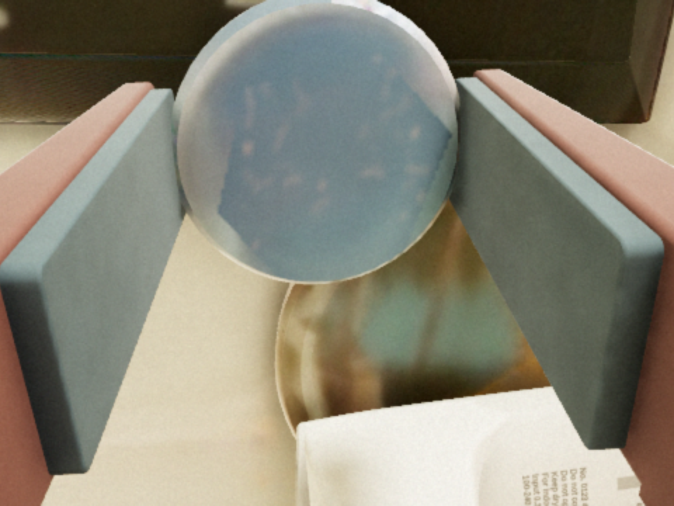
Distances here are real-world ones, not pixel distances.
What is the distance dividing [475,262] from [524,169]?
0.271ft

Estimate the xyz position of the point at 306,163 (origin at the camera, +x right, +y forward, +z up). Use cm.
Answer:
(-0.4, 10.1, 1.3)

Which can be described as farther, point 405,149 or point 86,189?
point 405,149

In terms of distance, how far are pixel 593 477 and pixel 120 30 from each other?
5.05 inches

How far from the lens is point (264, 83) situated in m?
0.096

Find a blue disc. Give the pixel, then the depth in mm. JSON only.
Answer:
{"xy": [282, 153], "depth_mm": 100}

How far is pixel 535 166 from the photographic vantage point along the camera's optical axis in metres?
0.069

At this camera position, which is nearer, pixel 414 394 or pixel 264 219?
pixel 264 219

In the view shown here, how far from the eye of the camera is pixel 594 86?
133 millimetres

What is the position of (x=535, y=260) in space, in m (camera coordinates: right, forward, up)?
(0.020, 0.070, -0.001)

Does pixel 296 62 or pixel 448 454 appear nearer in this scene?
pixel 296 62

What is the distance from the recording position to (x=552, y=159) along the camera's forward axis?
2.66 inches

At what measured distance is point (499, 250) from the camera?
83mm

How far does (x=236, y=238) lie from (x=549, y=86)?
0.227 ft

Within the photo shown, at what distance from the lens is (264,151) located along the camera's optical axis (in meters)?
0.100

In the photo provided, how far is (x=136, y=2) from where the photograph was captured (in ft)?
0.387

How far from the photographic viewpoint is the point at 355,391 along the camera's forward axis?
0.165 meters
